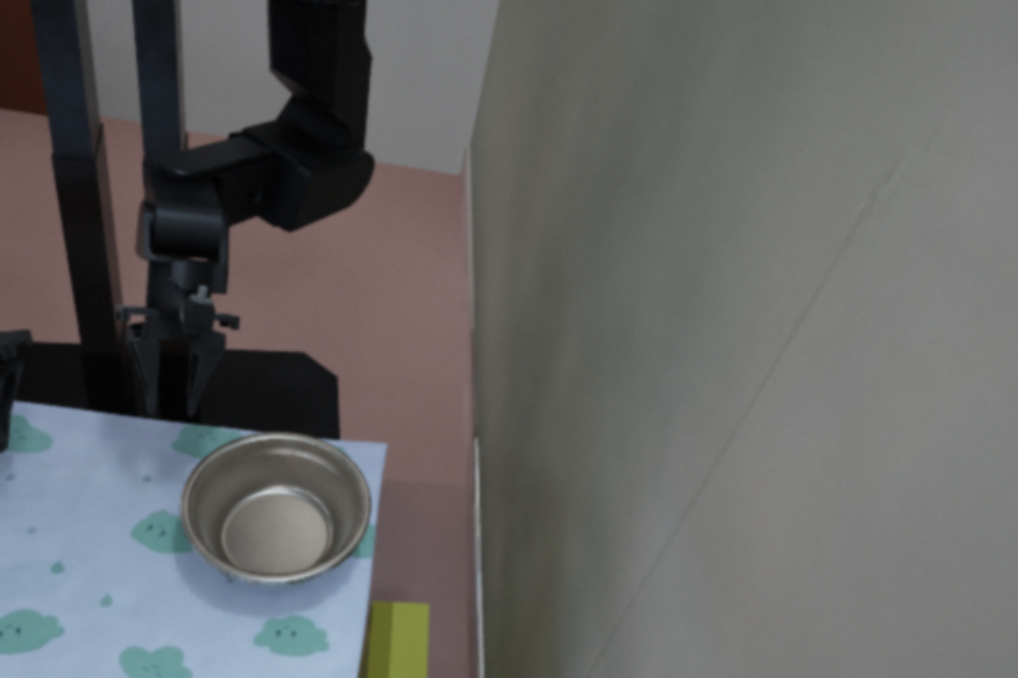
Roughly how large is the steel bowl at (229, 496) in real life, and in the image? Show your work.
Physical span ~ 18.1 cm
Edges: (179, 507), (370, 507)
Span in the image = 370 - 179 = 191 px
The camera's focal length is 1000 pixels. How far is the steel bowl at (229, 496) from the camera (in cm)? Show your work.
Depth = focal length * physical span / span in the image = 1000 * 18.1 / 191 = 94.8 cm
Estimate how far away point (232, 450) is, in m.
1.029
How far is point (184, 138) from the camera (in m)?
1.219
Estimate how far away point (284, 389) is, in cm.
186.9
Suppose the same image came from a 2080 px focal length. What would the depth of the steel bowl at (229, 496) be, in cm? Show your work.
Depth = focal length * physical span / span in the image = 2080 * 18.1 / 191 = 197.1 cm
